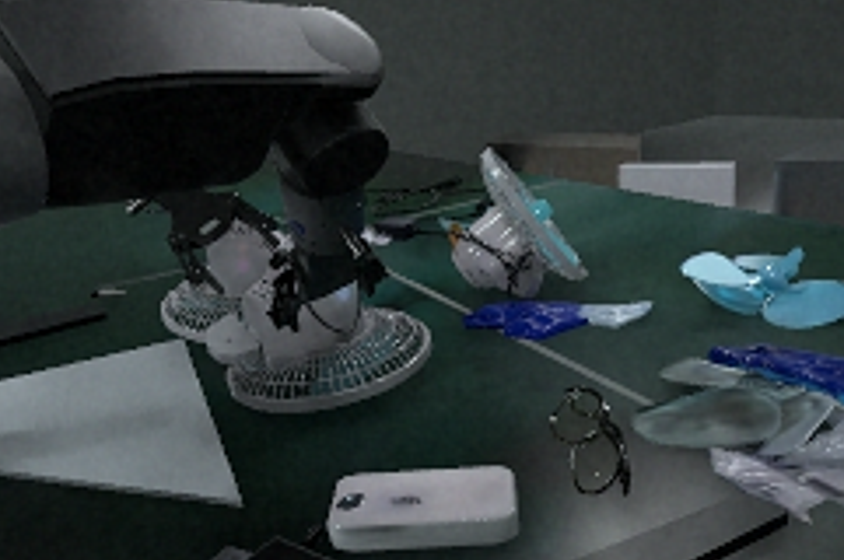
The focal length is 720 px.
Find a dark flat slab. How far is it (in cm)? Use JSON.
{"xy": [719, 533], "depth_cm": 46.8}
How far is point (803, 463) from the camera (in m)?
0.54
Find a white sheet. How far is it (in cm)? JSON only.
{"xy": [152, 435], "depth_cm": 68.3}
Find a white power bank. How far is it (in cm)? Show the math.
Position in the image: (478, 509)
Edges: (329, 514), (517, 504)
Size in the image = √((517 - 329)² + (514 - 504)²) = 188 px
Actual size ≈ 13.5 cm
Depth = focal length · actual size / size in the image = 720 · 13.5 / 188 = 51.7 cm
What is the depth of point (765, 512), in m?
0.48
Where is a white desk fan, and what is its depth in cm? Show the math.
Position in the image: (495, 243)
Edges: (470, 283), (546, 202)
Size in the image = √((546 - 470)² + (283 - 202)²) = 111 px
Actual size ≈ 14.9 cm
Depth = focal length · actual size / size in the image = 720 · 14.9 / 111 = 96.6 cm
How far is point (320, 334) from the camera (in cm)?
71.6
